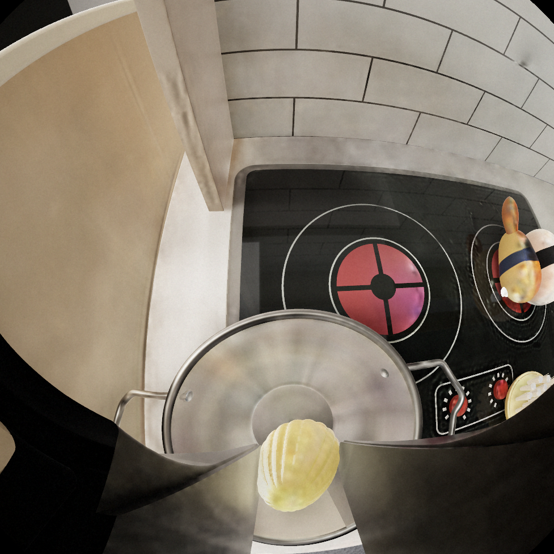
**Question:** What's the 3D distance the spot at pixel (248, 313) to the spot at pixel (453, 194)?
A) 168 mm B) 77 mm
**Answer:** A

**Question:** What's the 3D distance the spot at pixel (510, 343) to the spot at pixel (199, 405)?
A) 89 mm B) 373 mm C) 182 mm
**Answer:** C

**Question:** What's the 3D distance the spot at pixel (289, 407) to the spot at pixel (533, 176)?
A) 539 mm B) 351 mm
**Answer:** B

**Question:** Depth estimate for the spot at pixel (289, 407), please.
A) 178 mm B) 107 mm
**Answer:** B

